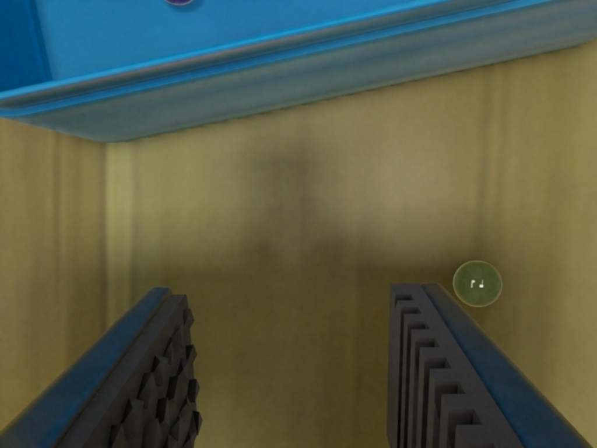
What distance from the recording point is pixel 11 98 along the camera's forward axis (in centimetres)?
9.5

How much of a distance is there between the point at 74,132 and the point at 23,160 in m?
0.043

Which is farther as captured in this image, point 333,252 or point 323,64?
point 333,252

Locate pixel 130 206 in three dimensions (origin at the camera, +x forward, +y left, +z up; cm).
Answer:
(15.8, 5.6, 0.6)

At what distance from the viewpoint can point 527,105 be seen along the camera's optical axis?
150 mm

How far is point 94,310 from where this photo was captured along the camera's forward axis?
160 mm

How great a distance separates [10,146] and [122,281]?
0.059m

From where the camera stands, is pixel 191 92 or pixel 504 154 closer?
pixel 191 92

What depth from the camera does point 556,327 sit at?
154mm

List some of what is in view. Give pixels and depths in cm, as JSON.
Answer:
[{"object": "green glass bead", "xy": [473, 283], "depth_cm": 14.1}]

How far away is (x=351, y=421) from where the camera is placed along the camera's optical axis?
0.522ft

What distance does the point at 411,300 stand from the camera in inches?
2.38

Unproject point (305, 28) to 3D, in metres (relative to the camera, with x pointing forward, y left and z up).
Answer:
(0.090, -0.001, 0.038)

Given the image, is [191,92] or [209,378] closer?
[191,92]

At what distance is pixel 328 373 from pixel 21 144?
12.9cm

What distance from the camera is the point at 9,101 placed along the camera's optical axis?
0.315 feet

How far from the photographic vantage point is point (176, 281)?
0.520 ft

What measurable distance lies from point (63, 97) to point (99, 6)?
6.8cm
